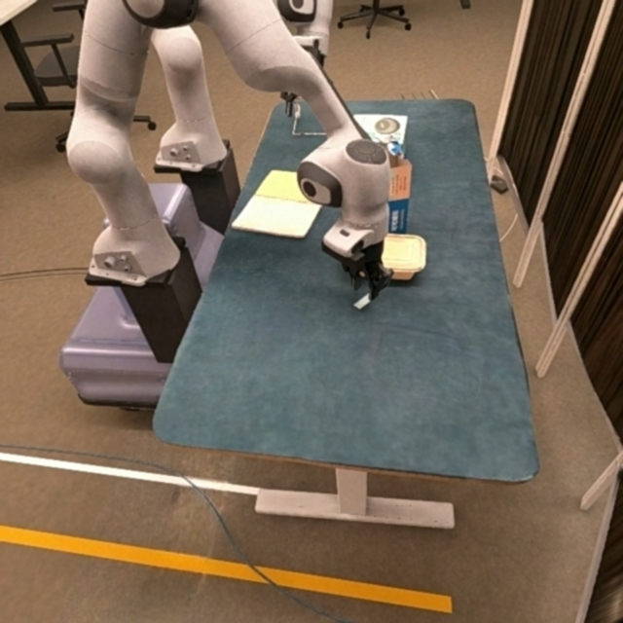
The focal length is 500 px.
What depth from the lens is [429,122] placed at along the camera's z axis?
5.398 ft

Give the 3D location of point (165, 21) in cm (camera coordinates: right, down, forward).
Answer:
(-22.4, -44.7, 76.4)

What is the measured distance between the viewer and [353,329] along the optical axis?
1064mm

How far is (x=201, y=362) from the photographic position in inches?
40.64

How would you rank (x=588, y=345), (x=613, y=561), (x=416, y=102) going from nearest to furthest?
(x=613, y=561) < (x=588, y=345) < (x=416, y=102)

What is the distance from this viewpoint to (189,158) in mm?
1506

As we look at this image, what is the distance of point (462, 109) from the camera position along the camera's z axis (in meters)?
1.688

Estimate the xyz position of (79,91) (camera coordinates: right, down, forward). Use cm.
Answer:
(-44.8, -42.4, 95.6)

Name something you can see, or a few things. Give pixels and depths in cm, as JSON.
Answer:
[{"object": "yellow spiral notebook", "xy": [288, 202], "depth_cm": 138.2}]

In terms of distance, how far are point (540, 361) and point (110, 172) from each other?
1.534m

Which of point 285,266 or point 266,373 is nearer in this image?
point 266,373

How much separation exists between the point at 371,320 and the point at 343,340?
81 millimetres

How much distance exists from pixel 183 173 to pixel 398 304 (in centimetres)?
85.9

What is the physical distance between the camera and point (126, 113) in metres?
0.995

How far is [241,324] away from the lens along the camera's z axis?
3.595 feet

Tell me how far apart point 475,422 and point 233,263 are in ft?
2.231

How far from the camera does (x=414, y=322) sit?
106.4 cm

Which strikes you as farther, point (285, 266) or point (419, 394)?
point (285, 266)
